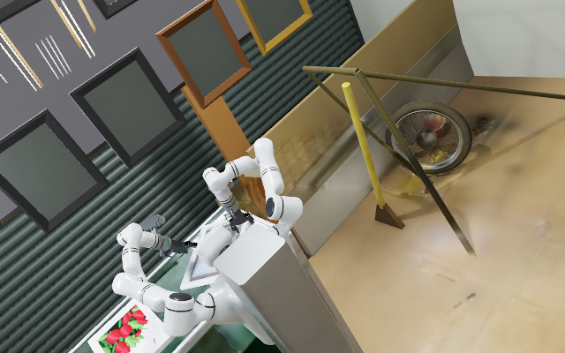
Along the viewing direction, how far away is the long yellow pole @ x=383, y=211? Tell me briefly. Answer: 3.03m, roughly.
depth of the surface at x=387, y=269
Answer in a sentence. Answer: I'd say 2.81m.
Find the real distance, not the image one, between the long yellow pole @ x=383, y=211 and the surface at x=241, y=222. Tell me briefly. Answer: Around 1.51m, point to point.
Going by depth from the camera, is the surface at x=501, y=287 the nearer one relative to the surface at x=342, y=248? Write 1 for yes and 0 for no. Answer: 1
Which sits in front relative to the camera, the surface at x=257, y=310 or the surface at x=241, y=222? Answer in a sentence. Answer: The surface at x=257, y=310 is the nearer one.
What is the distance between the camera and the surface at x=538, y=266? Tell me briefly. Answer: About 2.40m from the camera.
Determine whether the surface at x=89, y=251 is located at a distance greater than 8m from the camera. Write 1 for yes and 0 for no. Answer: 0
